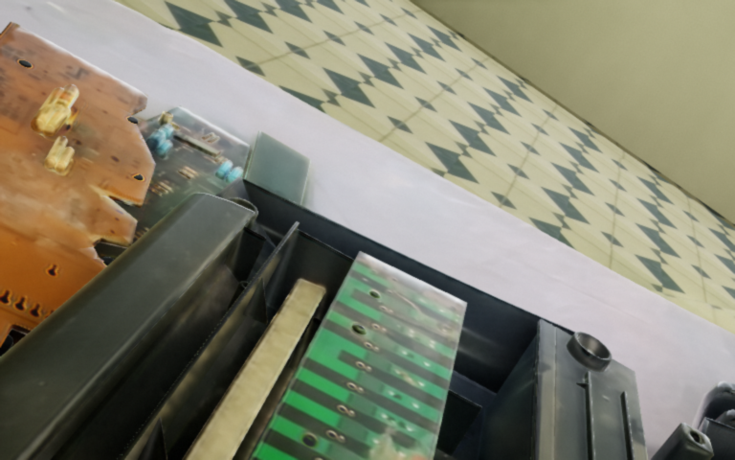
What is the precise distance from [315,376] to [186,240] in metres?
0.078

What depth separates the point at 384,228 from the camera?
0.514 metres

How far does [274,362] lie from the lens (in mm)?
307

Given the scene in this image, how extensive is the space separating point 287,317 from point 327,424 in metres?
0.079

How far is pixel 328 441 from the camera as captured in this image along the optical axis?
10.02 inches

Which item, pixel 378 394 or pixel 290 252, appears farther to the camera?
pixel 290 252

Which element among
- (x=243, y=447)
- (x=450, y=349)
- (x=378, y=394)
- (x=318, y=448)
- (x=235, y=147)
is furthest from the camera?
(x=235, y=147)

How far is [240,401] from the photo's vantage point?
283mm

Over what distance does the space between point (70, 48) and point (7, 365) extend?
31.9 cm

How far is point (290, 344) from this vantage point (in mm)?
320

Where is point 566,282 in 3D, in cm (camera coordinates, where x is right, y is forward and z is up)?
(12.2, 57.1, -3.2)

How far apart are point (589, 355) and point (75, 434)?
0.639 feet

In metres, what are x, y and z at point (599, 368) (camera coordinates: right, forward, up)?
(0.090, 0.359, -0.053)

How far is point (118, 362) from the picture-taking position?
9.91 inches

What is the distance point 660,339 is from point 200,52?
1.123 feet

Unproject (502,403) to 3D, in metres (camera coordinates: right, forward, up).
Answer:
(0.054, 0.370, -0.069)

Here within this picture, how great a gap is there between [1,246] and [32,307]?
0.027m

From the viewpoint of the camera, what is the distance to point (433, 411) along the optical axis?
11.39 inches

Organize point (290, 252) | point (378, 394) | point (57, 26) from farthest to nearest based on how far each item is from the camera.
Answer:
point (57, 26) > point (290, 252) > point (378, 394)

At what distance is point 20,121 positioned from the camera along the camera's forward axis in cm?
37.0

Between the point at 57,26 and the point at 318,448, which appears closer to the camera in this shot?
the point at 318,448

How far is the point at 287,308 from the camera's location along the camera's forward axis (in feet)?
1.120

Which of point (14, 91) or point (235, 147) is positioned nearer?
point (14, 91)
